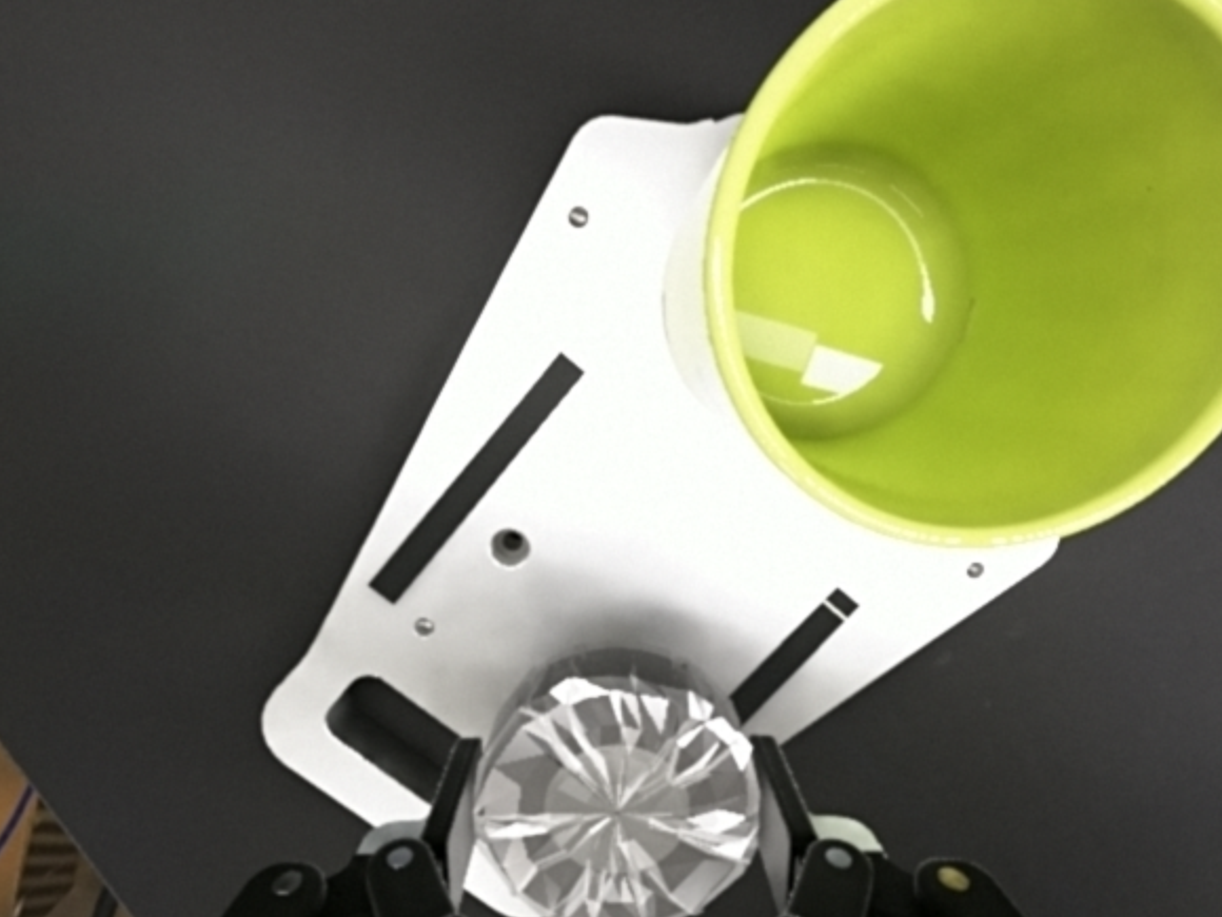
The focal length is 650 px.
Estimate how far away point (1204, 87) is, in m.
0.094
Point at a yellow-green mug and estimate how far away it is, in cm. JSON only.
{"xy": [1096, 171], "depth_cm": 11.9}
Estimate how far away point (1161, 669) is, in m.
0.233
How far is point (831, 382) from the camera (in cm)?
18.4
